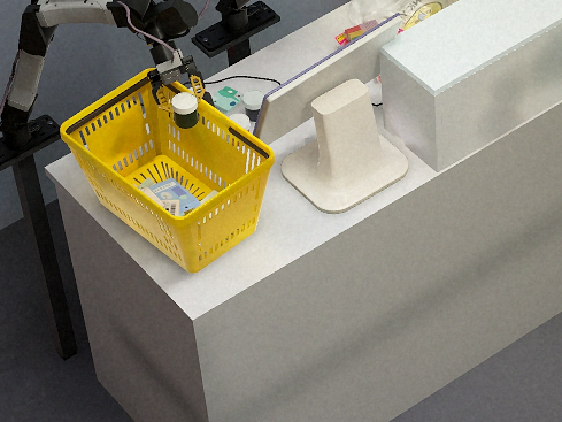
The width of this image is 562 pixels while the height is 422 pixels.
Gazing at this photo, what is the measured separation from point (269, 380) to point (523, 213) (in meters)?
0.752

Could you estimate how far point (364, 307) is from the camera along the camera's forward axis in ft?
15.617

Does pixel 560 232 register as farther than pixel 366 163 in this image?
Yes

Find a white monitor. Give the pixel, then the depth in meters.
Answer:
(344, 168), 4.574 meters

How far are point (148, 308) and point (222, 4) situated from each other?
31.07 inches

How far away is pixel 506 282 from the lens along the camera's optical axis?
16.629 ft

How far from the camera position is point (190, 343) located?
14.752ft

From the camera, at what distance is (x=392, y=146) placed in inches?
184.78

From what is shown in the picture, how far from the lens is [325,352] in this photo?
4767mm

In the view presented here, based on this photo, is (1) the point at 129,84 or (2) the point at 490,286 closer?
(1) the point at 129,84

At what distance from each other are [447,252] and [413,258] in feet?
0.369

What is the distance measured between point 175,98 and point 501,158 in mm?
811

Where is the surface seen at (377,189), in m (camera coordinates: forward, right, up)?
(4.606, 0.214, 0.048)

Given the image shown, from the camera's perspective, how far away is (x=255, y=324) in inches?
178.78

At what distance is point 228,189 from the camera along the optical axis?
4.336 m

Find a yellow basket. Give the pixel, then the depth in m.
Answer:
(223, 154), 4.555 m

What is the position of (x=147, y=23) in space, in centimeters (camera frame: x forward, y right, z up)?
(437.7, -28.2, 39.6)

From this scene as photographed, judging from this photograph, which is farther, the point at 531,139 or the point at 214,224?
the point at 531,139

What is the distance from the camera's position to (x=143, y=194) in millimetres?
4342
